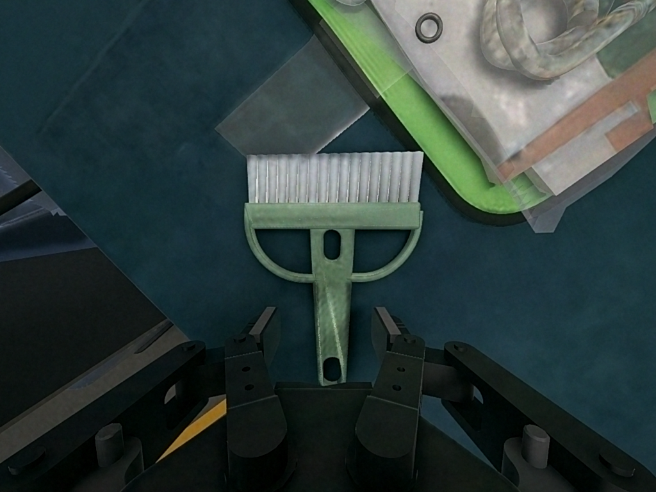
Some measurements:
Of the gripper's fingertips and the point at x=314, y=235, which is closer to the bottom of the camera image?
the gripper's fingertips

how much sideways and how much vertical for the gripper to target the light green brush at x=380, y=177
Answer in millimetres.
32 to the right, 86 up

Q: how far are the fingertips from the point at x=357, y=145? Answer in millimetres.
110

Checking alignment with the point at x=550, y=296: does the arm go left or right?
right

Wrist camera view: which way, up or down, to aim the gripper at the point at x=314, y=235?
up

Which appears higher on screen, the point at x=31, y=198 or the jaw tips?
the point at x=31, y=198

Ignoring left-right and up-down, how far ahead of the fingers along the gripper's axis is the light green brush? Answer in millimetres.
13

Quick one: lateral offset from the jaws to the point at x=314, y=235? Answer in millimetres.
7 to the left

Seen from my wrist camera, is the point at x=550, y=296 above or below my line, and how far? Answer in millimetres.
10 up

